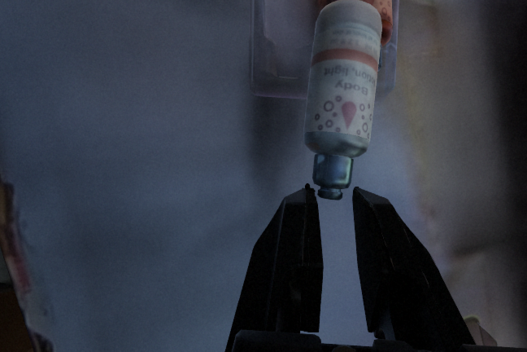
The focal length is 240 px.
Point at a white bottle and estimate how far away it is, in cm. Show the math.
Pixel: (341, 59)
Edges: (309, 74), (376, 81)
Apparent size = sqrt((376 - 309)^2 + (81 - 74)^2) = 67 px
True size: about 2.7 cm
Depth = focal length * true size / apparent size = 240 * 2.7 / 67 = 9.7 cm
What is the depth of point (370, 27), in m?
0.09
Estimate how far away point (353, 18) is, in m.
0.09
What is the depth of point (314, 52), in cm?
10.0
